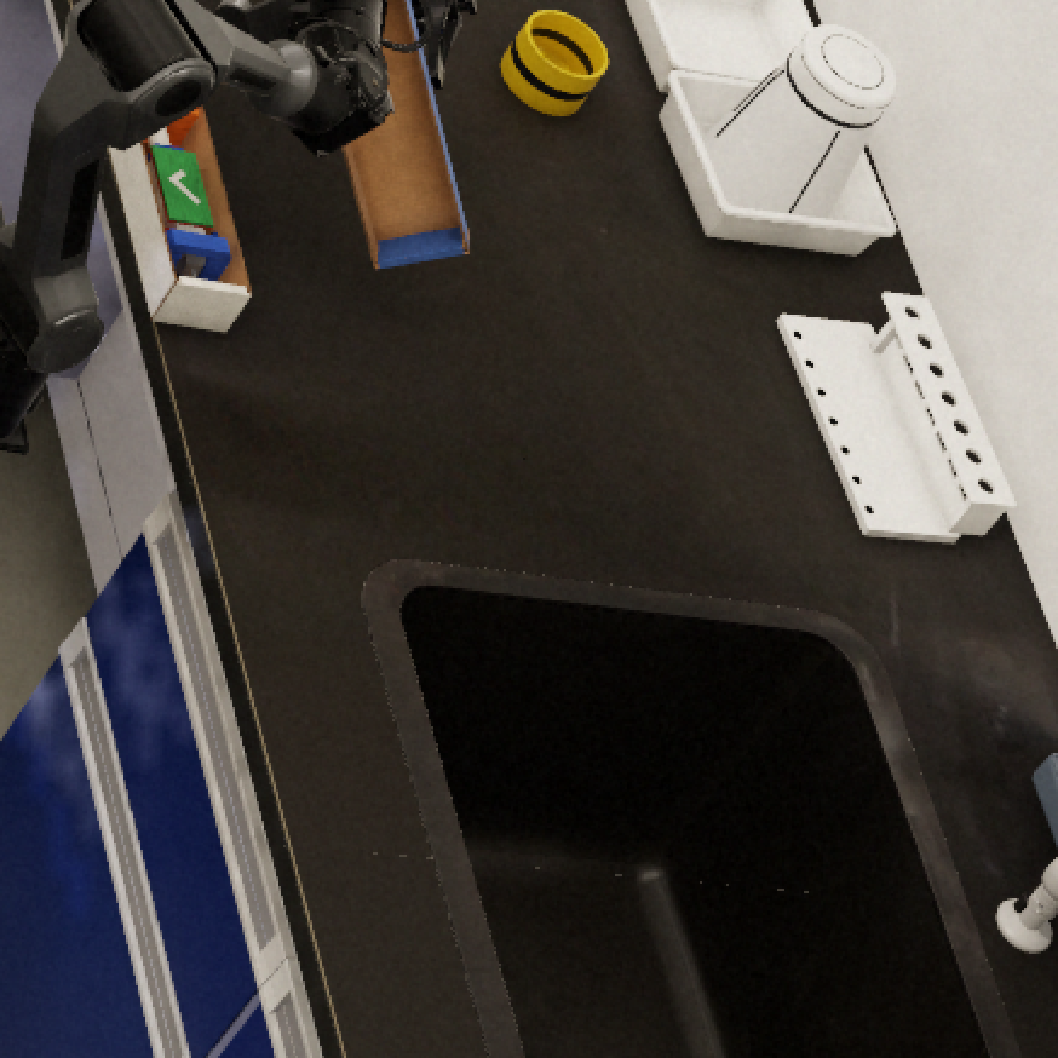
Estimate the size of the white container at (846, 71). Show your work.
Actual size: about 9.3 cm
Opposite edges: (799, 43), (883, 108)
Apparent size = sqrt((883 - 799)^2 + (108 - 43)^2) = 106 px
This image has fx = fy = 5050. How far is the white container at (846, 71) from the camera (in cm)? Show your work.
Depth = focal length * actual size / apparent size = 5050 * 9.3 / 106 = 443.1 cm
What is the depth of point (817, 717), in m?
4.235
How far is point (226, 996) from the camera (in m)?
3.864
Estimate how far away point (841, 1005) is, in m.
4.155
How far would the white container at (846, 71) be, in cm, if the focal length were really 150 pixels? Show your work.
Depth = focal length * actual size / apparent size = 150 * 9.3 / 106 = 13.2 cm
